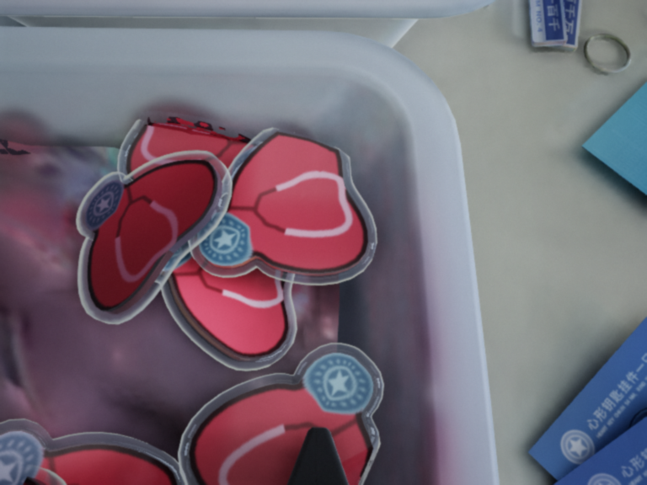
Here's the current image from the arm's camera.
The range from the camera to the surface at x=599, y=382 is 18.8 cm.
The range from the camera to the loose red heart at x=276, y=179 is 14.4 cm.
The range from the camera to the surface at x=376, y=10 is 16.0 cm.
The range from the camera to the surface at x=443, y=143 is 13.8 cm.
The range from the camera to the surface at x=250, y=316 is 14.4 cm.
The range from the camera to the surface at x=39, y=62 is 14.7 cm.
